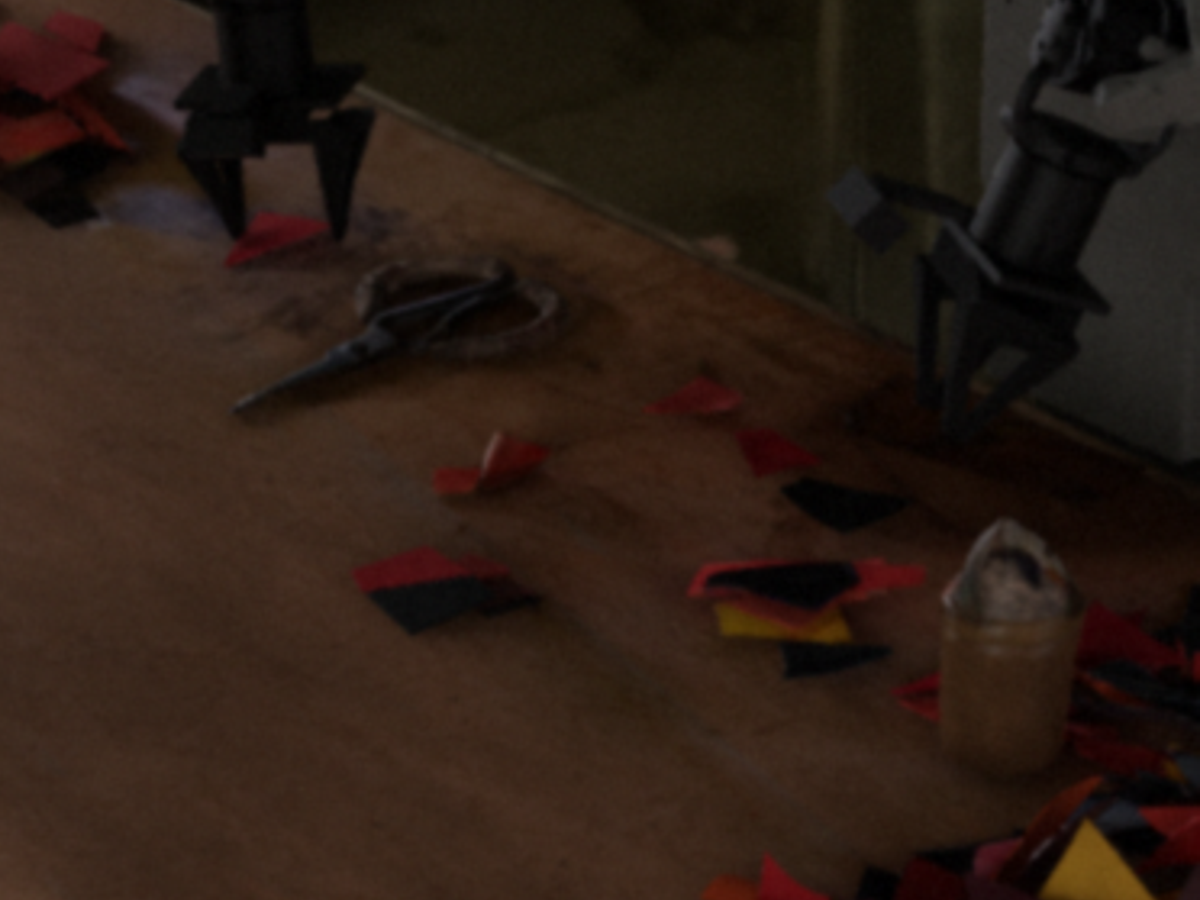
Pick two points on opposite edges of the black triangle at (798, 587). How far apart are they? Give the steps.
Real size ≈ 6.5 cm
Edges: (726, 587), (850, 587)
Apparent size = 850 - 726 = 124 px
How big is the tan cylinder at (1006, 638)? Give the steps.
Real size ≈ 12.6 cm
Edges: (983, 773), (1026, 529)
Apparent size = sqrt((1026 - 983)^2 + (773 - 529)^2) = 248 px
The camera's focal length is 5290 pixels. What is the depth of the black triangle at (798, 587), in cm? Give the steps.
Distance = focal length * real size / apparent size = 5290 * 6.5 / 124 = 277.3 cm
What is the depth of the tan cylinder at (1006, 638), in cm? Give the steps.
Distance = focal length * real size / apparent size = 5290 * 12.6 / 248 = 268.8 cm
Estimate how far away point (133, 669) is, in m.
2.76
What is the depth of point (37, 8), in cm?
357.4
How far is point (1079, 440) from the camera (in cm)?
298.9
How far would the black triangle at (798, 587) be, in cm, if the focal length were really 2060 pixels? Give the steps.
Distance = focal length * real size / apparent size = 2060 * 6.5 / 124 = 108.0 cm
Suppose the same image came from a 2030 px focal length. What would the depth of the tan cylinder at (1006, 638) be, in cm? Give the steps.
Distance = focal length * real size / apparent size = 2030 * 12.6 / 248 = 103.1 cm
